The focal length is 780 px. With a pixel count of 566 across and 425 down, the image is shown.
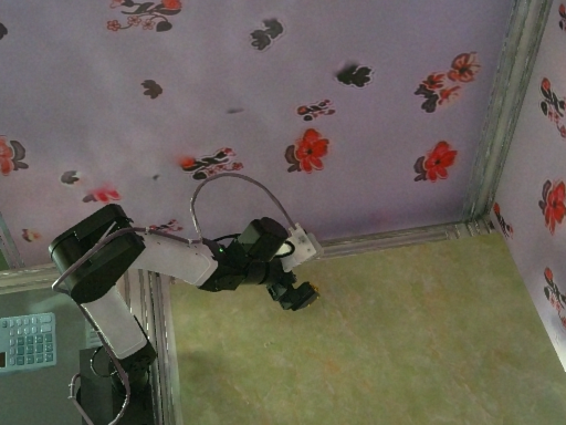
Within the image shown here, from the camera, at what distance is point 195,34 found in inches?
49.76

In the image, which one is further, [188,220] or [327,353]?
[188,220]

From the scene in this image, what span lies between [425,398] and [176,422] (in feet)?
1.482

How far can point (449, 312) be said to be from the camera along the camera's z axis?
153.4cm

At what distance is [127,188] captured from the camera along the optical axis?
1.507 meters

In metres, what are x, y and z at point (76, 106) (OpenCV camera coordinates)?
(-0.350, -0.179, 1.334)

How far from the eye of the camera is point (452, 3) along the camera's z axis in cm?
130.5

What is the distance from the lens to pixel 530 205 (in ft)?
4.930

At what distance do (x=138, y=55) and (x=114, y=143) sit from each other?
0.200m

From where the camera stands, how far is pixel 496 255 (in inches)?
63.82

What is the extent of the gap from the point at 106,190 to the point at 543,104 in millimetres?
819

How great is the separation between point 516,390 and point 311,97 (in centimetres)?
64.7

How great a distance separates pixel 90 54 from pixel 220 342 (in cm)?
58.8

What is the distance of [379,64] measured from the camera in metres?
1.379

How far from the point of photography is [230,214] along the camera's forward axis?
161.6 centimetres

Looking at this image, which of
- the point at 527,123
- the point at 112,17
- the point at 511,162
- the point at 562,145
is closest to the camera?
the point at 112,17

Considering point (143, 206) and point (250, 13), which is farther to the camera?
point (143, 206)

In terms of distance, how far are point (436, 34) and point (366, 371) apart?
0.619m

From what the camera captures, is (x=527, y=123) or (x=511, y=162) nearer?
(x=527, y=123)

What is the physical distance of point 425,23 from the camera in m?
1.327

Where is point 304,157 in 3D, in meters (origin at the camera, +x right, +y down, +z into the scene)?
(0.042, -0.106, 1.526)

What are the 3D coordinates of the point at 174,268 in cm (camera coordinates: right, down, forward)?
(-16.9, 8.6, 121.6)

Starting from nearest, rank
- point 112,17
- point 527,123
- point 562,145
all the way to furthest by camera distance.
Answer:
1. point 112,17
2. point 562,145
3. point 527,123
